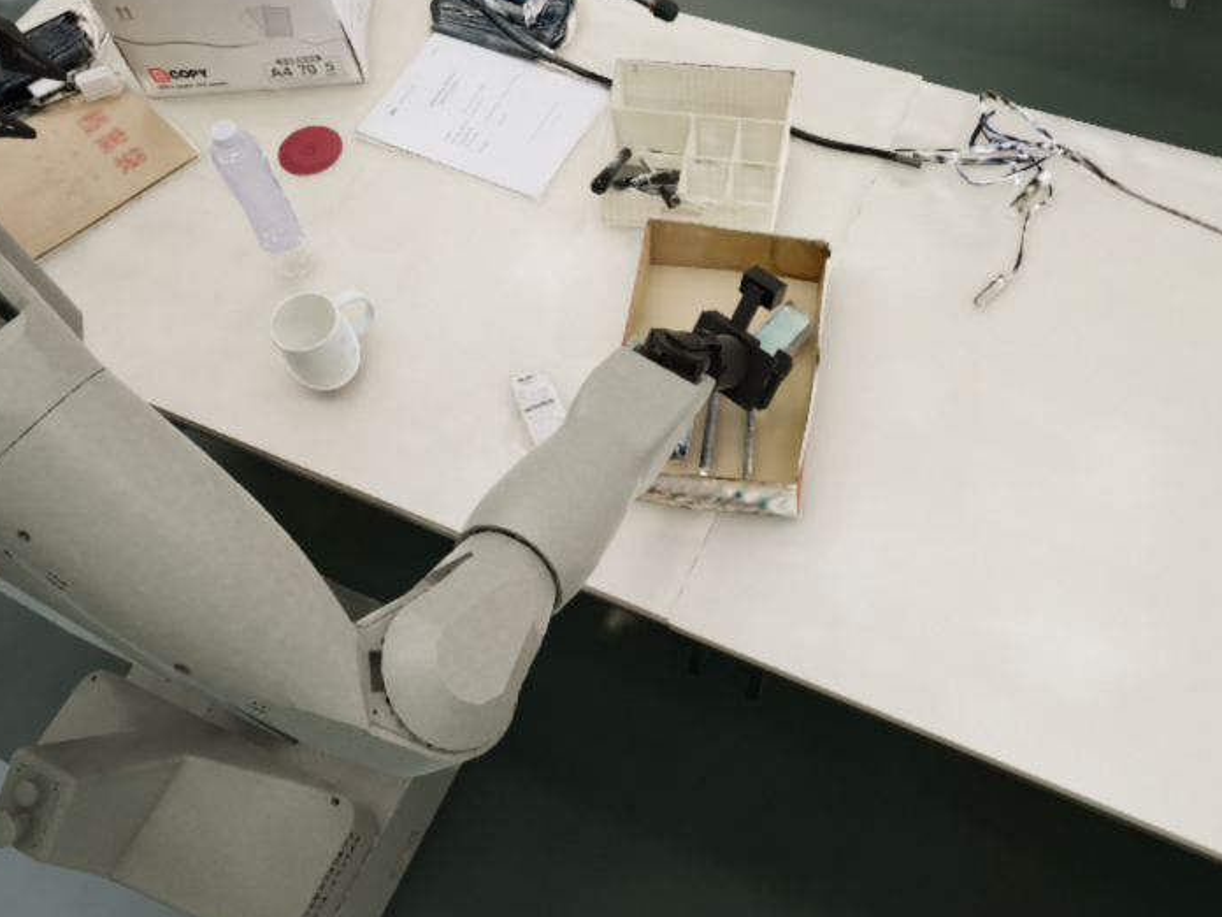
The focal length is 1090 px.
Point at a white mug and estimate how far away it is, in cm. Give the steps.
Pixel: (311, 327)
Edges: (321, 293), (324, 389)
Span in pixels = √((324 - 321)² + (389 - 293)²) = 96 px
True span ≈ 11.2 cm
Depth = focal length · true span / span in pixels = 1090 · 11.2 / 96 = 127.2 cm
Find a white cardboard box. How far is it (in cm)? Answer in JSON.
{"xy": [292, 0], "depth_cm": 141.9}
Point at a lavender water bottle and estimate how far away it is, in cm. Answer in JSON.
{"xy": [265, 204], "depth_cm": 127.9}
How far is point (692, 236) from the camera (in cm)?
132.1
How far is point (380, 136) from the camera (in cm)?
150.2
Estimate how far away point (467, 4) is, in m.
1.573
